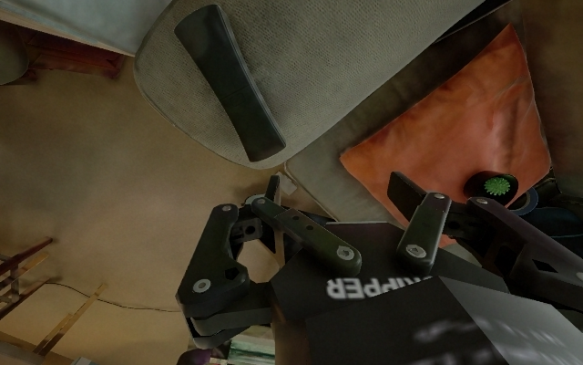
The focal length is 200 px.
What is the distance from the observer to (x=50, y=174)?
3.457 feet

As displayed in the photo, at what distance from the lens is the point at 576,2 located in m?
0.298

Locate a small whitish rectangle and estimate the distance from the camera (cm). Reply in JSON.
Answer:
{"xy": [287, 183], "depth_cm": 105.2}

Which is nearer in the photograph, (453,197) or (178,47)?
(178,47)

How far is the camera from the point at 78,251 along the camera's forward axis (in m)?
1.288

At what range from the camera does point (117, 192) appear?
1102 millimetres

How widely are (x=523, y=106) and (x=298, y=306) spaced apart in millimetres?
576

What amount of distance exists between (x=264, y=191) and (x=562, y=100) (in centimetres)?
99.7

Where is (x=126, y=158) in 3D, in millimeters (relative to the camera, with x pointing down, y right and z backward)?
(-121, -830, -1015)

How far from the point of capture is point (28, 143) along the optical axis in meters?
0.982

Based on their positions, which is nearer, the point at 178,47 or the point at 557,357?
the point at 557,357

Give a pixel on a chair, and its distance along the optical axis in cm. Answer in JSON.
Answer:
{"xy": [43, 243], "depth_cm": 119.8}

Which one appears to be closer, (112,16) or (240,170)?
(112,16)

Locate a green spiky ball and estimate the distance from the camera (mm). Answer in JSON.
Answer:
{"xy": [496, 188], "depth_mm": 412}

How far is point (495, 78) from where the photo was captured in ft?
1.149

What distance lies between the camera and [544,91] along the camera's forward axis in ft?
1.353

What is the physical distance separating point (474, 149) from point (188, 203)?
120.6 cm

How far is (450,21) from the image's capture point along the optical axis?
29.3cm

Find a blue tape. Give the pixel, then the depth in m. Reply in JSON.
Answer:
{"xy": [532, 191], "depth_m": 0.558}

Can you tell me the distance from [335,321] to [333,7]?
0.956 ft

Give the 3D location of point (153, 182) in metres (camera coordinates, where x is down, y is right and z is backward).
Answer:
(-0.002, -0.732, -1.073)
